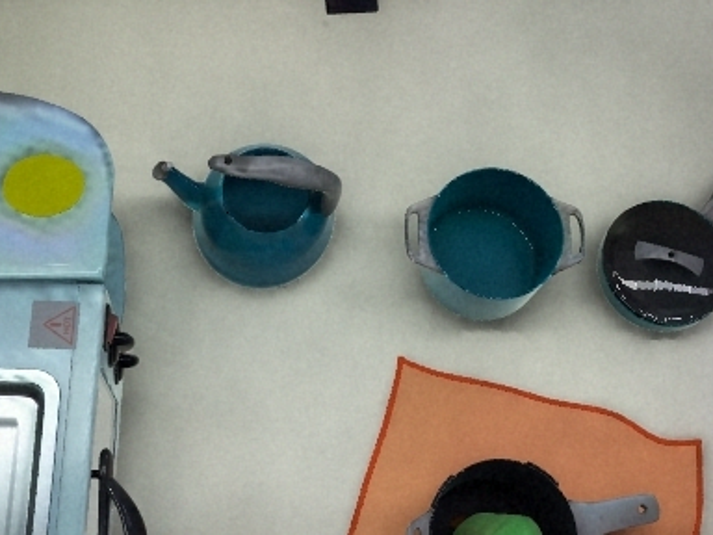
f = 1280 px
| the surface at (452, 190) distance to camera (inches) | 42.3 |
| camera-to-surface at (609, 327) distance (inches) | 43.8 |
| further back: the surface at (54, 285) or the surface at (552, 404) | surface at (552, 404) |
